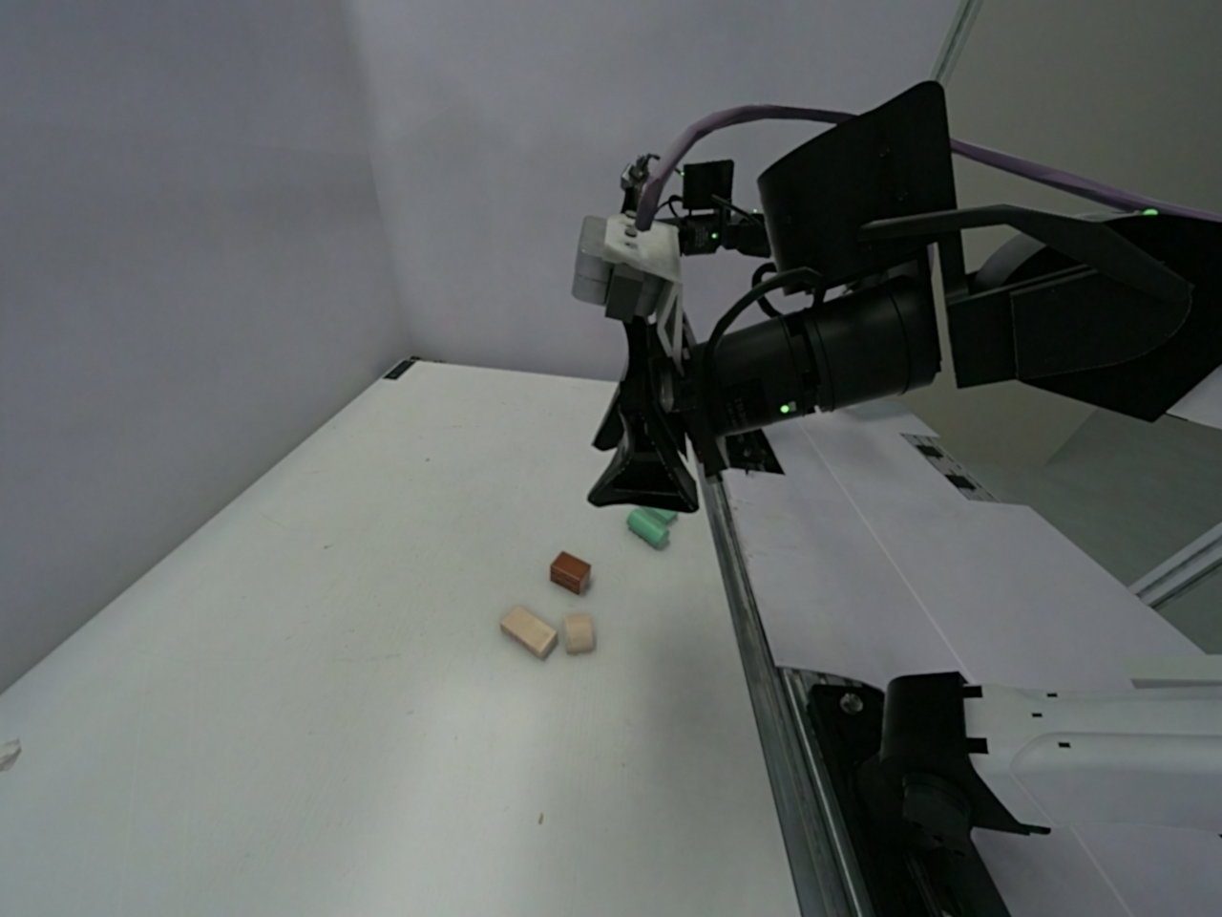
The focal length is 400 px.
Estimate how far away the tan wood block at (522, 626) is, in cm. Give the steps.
Actual span ≈ 6.2 cm
Edge pixels: (507, 615), (551, 647)
Span in pixels = sqrt((551 - 507)^2 + (647 - 615)^2) = 54 px
Depth = focal length * actual span / span in pixels = 400 * 6.2 / 54 = 45.9 cm
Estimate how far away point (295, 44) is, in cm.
62.6
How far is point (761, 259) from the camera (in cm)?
91.7
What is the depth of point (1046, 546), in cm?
67.7
